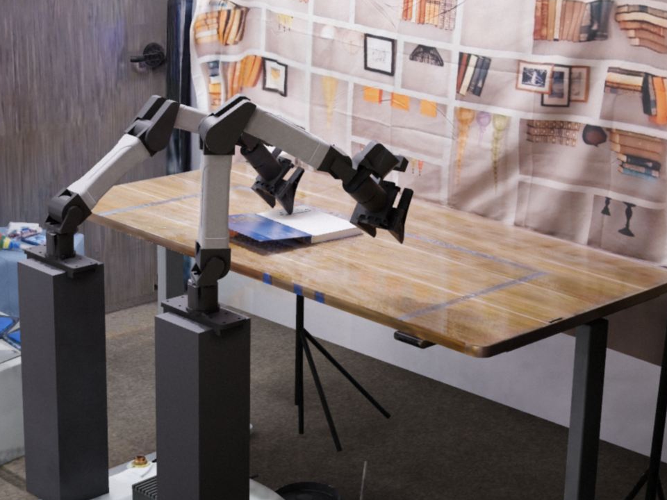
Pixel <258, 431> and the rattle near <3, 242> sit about 1.02 metres from each other.
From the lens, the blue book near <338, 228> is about 3.72 metres away.
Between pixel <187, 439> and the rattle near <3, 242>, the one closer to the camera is pixel <187, 439>.
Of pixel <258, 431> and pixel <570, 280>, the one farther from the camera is pixel <258, 431>.
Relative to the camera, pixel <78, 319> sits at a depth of 3.47 metres.
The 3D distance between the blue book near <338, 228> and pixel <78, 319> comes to 0.67 metres.
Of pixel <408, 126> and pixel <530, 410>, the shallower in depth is pixel <408, 126>.
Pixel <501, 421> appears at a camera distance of 4.85 metres.
